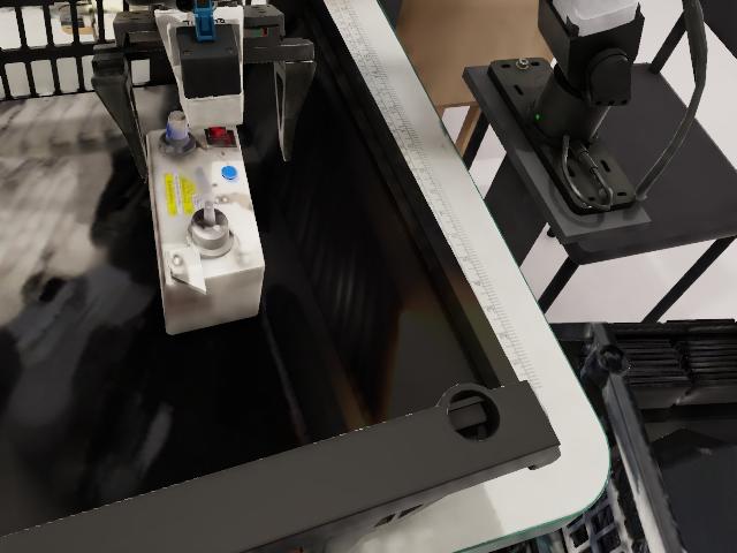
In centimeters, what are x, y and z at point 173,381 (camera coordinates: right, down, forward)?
(-12.8, 6.9, 49.2)

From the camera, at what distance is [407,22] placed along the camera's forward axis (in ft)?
4.101

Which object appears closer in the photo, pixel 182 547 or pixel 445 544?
pixel 182 547

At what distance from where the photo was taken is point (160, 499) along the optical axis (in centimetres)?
28.0

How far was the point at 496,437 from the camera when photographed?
1.054ft

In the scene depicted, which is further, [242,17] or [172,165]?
[172,165]

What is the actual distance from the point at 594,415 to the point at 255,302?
0.878ft

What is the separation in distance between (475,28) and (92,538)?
3.960 ft

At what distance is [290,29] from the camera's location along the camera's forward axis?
651 mm

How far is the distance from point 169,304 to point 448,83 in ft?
3.409

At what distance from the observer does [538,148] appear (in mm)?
705

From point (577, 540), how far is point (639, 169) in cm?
67.5

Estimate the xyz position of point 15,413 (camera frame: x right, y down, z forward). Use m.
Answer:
(-0.216, 0.084, 0.460)

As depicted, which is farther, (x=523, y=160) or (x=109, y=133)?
(x=523, y=160)

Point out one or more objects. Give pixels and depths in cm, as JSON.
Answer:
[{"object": "white box", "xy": [225, 236], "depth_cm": 47.8}]

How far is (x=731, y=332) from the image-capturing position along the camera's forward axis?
2.562ft

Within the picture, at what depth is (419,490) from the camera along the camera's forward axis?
0.989 ft

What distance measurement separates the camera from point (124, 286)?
0.526 metres
